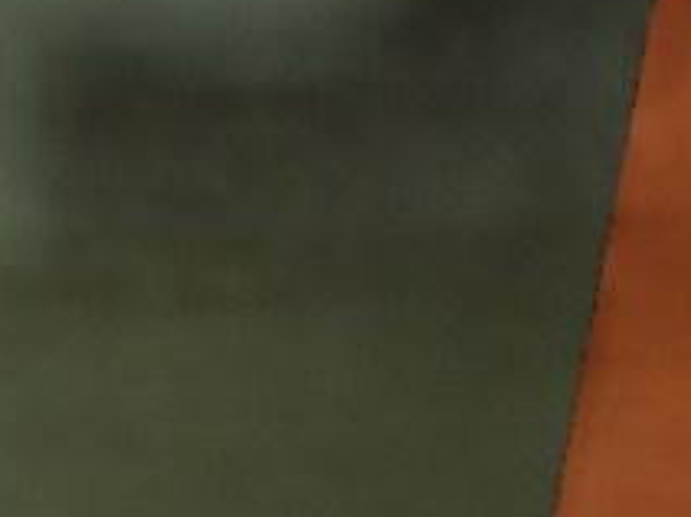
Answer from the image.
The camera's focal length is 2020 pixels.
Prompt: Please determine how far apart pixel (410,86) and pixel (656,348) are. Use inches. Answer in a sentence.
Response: The actual distance between pixel (410,86) and pixel (656,348) is close to 3.6 inches.

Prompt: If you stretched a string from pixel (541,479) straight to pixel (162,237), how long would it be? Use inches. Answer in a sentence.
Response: The real-world distance between pixel (541,479) and pixel (162,237) is approximately 4.5 inches.

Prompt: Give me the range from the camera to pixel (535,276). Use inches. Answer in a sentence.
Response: Pixel (535,276) has a depth from the camera of 19.0 inches.

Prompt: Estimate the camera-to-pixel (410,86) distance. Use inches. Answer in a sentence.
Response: The camera is separated from pixel (410,86) by 18.2 inches.

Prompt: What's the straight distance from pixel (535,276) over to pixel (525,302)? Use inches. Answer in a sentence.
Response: Measured point to point, pixel (535,276) and pixel (525,302) are 0.3 inches apart.

